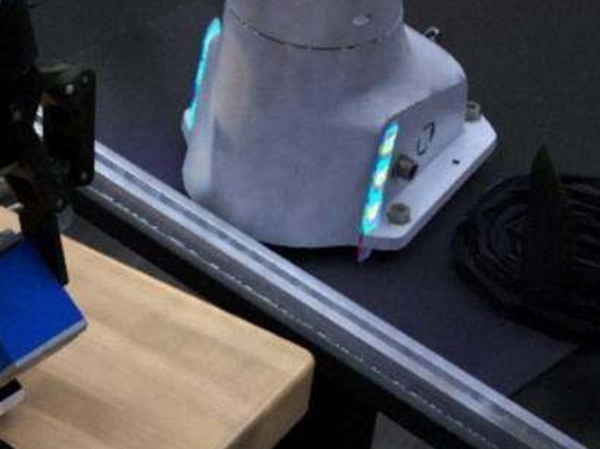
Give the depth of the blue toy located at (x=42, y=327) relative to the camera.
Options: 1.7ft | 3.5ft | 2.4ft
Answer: 3.5ft
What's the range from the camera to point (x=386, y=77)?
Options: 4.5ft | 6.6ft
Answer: 4.5ft
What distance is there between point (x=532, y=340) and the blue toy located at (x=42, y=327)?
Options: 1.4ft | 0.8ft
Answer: 1.4ft
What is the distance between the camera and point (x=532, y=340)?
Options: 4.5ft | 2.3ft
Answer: 4.5ft
